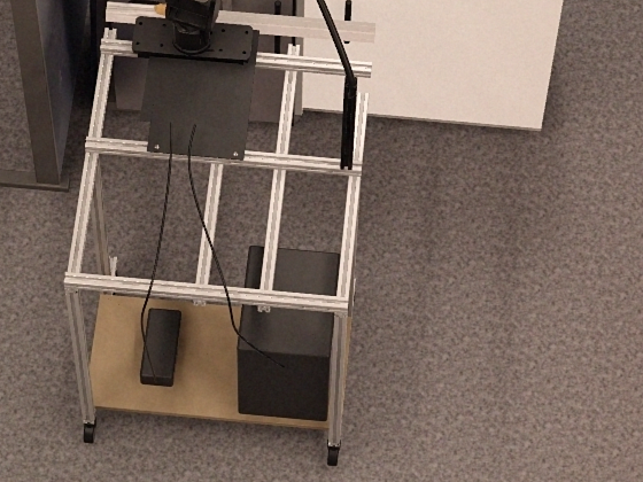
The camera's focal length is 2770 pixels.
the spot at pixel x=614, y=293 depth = 516 cm
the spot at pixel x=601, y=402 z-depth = 505 cm
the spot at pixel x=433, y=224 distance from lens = 522 cm
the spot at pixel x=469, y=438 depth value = 501 cm
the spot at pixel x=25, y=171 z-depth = 524 cm
